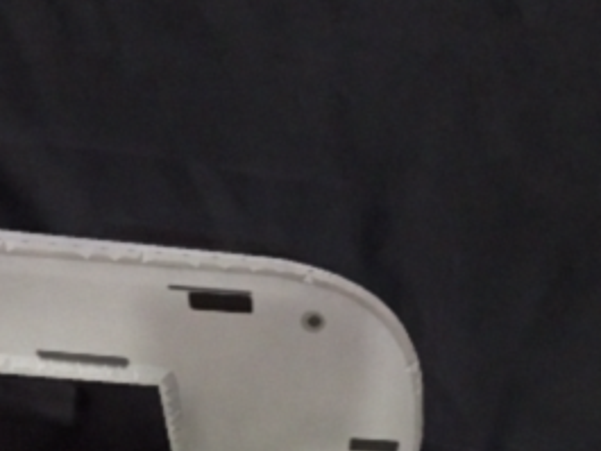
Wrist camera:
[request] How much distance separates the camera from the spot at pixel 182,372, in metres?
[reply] 0.088 m.
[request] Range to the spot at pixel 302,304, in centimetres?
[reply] 7.9 cm.
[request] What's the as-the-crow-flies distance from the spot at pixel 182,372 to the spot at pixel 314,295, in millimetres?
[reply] 34 mm.
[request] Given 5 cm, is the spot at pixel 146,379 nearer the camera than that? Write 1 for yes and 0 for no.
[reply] 0
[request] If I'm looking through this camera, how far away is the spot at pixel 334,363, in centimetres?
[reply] 8.2 cm.
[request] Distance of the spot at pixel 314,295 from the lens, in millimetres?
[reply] 78 mm.
